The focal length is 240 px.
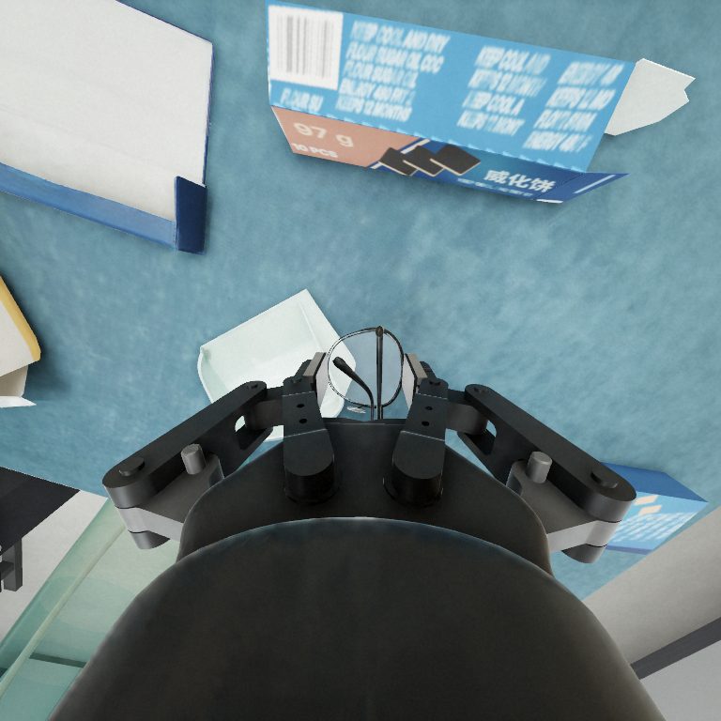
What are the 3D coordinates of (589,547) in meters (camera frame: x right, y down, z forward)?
(0.060, 0.049, 0.064)

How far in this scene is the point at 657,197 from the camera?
8.12 inches

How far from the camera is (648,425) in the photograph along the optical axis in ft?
0.961

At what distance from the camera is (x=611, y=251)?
0.221m

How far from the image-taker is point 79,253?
0.219 metres

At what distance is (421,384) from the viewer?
110mm

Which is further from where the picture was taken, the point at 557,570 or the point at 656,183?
the point at 557,570

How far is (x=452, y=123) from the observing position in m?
0.147

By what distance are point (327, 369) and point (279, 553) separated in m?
0.131

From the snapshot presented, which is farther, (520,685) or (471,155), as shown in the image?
(471,155)

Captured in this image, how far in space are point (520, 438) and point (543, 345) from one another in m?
0.227

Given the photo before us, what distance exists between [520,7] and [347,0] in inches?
4.60

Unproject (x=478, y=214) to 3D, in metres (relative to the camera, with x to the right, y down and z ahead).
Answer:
(0.102, -0.126, 0.210)

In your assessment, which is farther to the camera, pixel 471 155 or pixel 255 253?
pixel 255 253

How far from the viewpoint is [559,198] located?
0.197m

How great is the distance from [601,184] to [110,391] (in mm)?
486

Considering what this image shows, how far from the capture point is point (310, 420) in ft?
0.253
